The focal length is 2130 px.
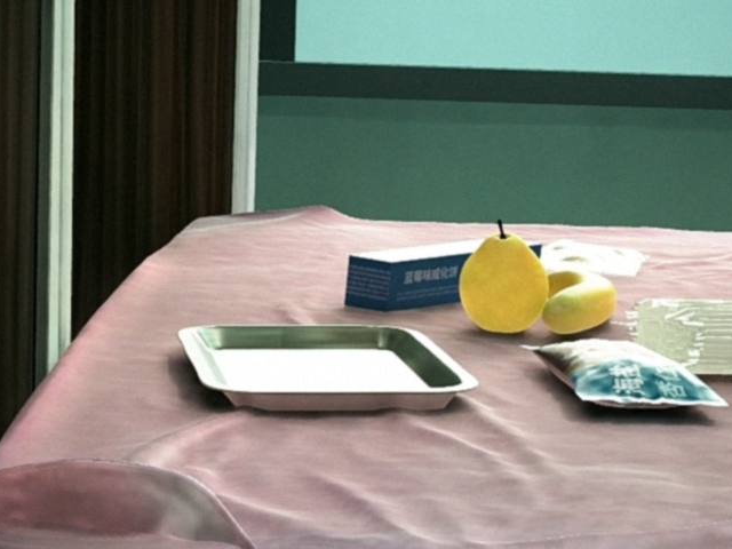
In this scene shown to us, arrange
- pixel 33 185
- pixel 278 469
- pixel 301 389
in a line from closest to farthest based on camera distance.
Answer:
1. pixel 278 469
2. pixel 301 389
3. pixel 33 185

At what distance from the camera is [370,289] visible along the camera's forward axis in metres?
1.828

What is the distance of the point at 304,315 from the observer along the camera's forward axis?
1787 millimetres

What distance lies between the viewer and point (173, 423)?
1.358 m

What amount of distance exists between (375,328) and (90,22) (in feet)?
2.963

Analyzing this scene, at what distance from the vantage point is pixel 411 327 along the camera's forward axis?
1.751 m

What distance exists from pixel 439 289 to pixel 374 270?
0.074m

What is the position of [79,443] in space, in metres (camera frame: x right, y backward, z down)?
(-0.175, -1.301, 0.103)

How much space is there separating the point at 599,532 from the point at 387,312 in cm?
70.5

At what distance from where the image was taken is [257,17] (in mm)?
2601

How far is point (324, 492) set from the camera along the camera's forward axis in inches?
46.93

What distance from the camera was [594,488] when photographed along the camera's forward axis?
1209mm

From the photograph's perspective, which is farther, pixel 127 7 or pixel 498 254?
pixel 127 7

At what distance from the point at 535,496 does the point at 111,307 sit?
0.689 meters

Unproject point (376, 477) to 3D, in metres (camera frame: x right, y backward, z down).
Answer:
(0.006, -1.233, 0.118)

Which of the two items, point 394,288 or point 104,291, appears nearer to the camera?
point 394,288

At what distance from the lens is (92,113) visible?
2439mm

